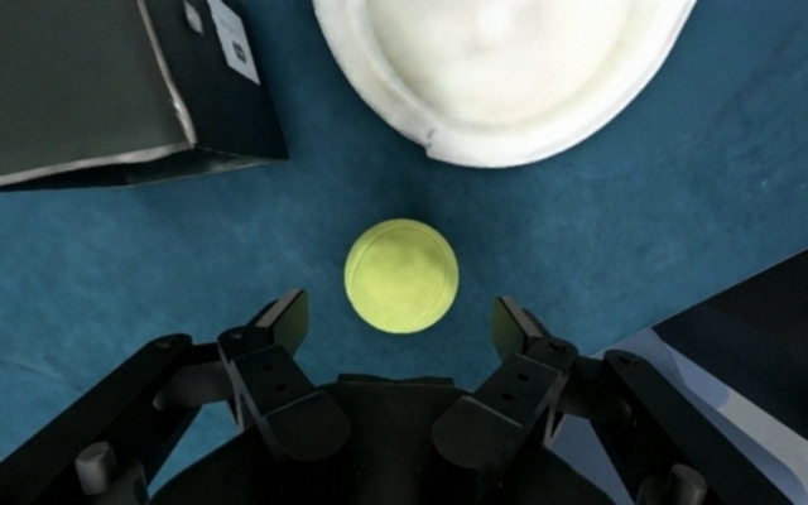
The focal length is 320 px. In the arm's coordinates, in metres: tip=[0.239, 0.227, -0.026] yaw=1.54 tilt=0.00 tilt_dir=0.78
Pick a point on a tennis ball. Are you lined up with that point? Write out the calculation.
Tennis ball: at (407, 292)
Going straight down, the gripper lands at: (400, 302)
Gap right in the image ≈ 0.003 m
Gap up in the image ≈ 0.006 m
Image right, in the arm's axes = (cos(yaw), sin(yaw)) = (cos(1.54), sin(1.54)) = (0.031, 1.000)
Image up, in the arm's axes = (-sin(yaw), cos(yaw)) = (-1.000, 0.031)
Move = gap right * image right + gap up * image up = 0.003 * (0.031, 1.000) + 0.006 * (-1.000, 0.031) = (-0.006, 0.003) m
Target = tip + move = (0.239, 0.227) + (-0.006, 0.003) = (0.233, 0.230) m
Length of the move = sqrt((-0.006)^2 + 0.003^2) = 0.007 m
Lined up (within 0.02 m)? 0.007 < 0.02, so yes
